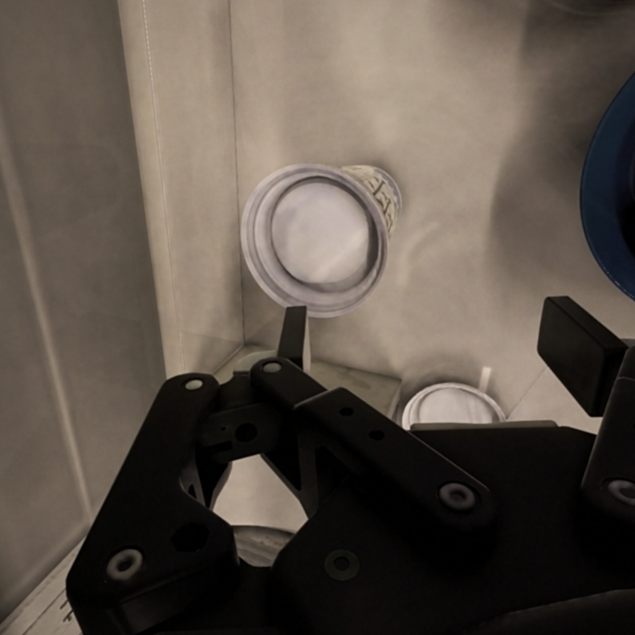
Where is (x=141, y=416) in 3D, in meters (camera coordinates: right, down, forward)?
(-0.143, 0.080, 0.381)

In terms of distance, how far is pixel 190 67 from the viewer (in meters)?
0.331

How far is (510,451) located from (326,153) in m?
0.333

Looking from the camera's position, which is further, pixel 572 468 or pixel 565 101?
pixel 565 101

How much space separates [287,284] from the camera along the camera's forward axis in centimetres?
30.5

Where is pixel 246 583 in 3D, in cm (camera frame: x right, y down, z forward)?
(-1.1, 4.2, 7.5)

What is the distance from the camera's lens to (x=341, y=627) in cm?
6.2

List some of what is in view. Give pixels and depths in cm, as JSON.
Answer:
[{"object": "small white plastic lid", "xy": [287, 227], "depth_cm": 29.3}]

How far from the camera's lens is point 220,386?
12.0 centimetres

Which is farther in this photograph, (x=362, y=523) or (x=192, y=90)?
(x=192, y=90)

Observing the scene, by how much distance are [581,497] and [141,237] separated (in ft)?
1.084

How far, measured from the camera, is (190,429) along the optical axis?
97mm

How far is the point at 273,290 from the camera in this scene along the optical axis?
303 millimetres

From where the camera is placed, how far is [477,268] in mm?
375

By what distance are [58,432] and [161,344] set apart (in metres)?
0.108

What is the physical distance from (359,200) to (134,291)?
0.599 ft

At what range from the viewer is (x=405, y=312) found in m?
0.412
